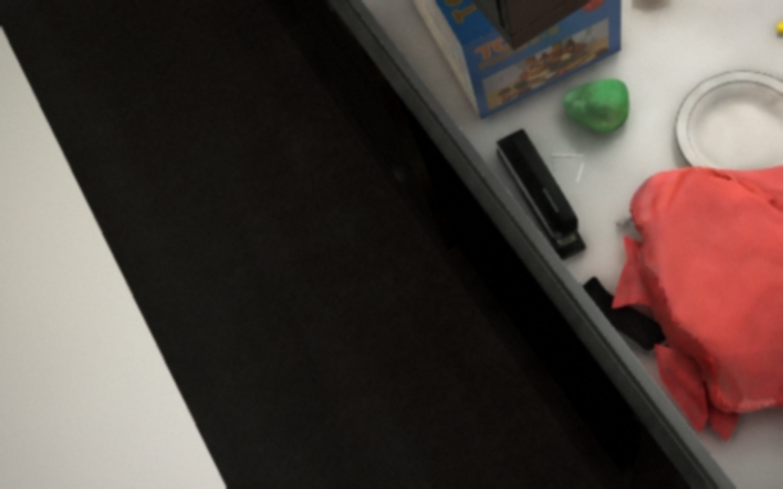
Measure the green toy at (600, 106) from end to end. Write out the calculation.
True size ≈ 7.9 cm
Edges: (562, 106), (629, 106)
Size in pixels = 629 - 562 = 67 px
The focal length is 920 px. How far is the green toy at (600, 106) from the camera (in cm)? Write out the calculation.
Distance = focal length × true size / size in pixels = 920 × 7.9 / 67 = 108.5 cm
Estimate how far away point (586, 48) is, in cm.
112.6
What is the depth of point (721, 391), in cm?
92.3
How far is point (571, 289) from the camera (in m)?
0.955
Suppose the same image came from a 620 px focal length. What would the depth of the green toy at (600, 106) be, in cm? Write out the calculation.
Distance = focal length × true size / size in pixels = 620 × 7.9 / 67 = 73.1 cm
